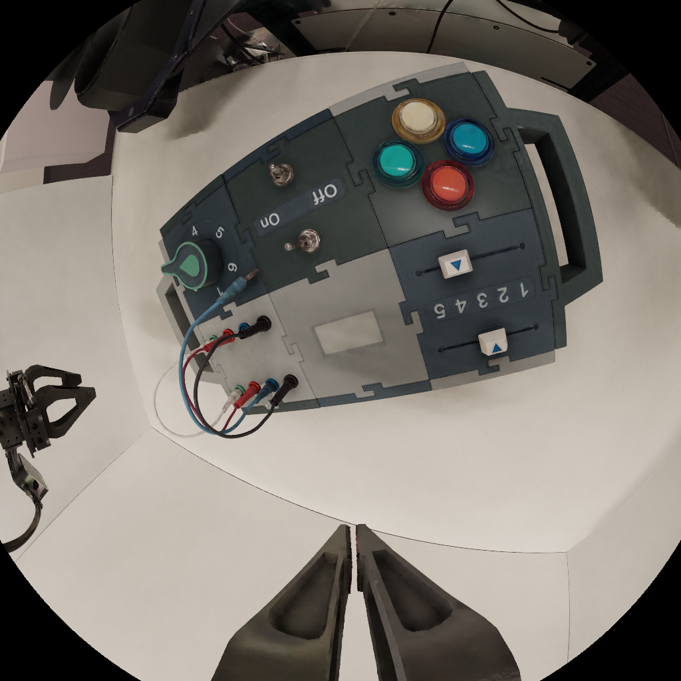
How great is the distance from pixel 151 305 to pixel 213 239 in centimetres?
29.2

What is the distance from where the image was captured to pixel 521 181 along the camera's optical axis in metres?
0.121

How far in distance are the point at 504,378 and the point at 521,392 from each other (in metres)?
0.032

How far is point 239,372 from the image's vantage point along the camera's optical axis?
0.837ft

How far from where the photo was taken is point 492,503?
339 mm

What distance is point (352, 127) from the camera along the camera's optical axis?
13.9 centimetres

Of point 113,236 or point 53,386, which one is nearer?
point 53,386

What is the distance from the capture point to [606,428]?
232 millimetres

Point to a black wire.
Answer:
[217, 432]

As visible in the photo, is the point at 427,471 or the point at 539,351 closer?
the point at 539,351

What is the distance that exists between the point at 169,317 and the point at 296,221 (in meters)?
0.188

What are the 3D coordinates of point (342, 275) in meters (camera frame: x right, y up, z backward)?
(0.002, 0.045, -0.184)

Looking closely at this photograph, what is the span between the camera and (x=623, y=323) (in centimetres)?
18.6

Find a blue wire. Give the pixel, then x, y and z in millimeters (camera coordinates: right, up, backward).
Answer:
(205, 314), at (-97, 19, -179)

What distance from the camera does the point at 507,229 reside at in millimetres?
137

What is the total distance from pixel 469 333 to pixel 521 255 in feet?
0.211

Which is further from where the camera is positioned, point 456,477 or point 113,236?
point 113,236

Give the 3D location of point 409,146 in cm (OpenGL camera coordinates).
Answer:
(4.2, 11.7, -13.2)

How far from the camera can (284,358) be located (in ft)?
0.754
